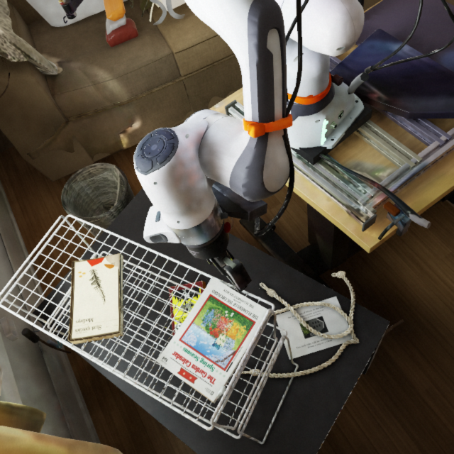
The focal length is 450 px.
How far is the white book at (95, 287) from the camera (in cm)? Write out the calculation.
Actual span ≈ 17.9 cm
Edge pixels: (95, 258), (95, 341)
Apparent span = 341 - 258 = 83 px
Distance = focal length * actual span / apparent span = 450 * 17.9 / 83 = 97.0 cm
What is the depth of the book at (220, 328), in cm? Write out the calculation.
Actual span ≈ 19.0 cm
Edge pixels: (185, 382), (243, 295)
Apparent span = sqrt((243 - 185)^2 + (382 - 295)^2) = 105 px
Distance = focal length * actual span / apparent span = 450 * 19.0 / 105 = 81.4 cm
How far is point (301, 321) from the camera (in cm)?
120.1
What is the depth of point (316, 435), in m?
1.07
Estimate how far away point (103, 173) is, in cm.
183.6
